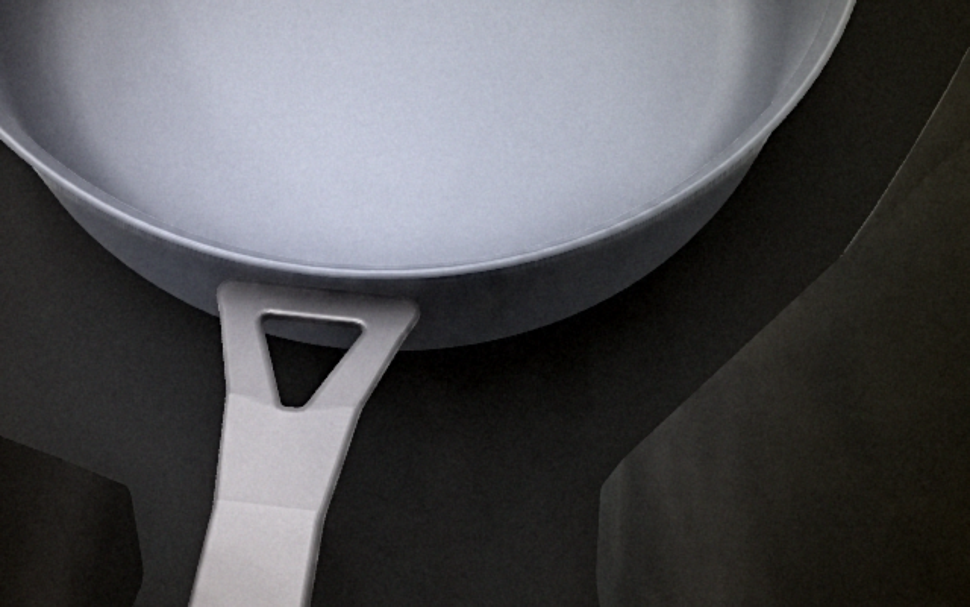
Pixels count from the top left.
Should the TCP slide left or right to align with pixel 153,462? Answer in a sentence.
Measured against the claw, pixel 153,462 lies left.

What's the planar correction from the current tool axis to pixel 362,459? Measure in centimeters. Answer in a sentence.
In the gripper frame, pointing the fingers straight at pixel 362,459 calls for a shift of 0.4 cm to the left and 1.0 cm down.

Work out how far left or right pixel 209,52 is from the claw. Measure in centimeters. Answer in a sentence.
Seen from the wrist camera, pixel 209,52 is offset from the fingertips by 2.9 cm to the left.

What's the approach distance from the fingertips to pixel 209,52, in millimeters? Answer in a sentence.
The gripper's remaining advance to be level with pixel 209,52 is 71 mm.

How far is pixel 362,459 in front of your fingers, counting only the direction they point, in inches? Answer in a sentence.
The fingertips would draw even with pixel 362,459 after a forward move of 1.1 in.

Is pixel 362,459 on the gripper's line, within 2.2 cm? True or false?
True

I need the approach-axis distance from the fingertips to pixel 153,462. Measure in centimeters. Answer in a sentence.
Counting only the direction the gripper points, pixel 153,462 is ahead of the jaw tips by 2.7 cm.

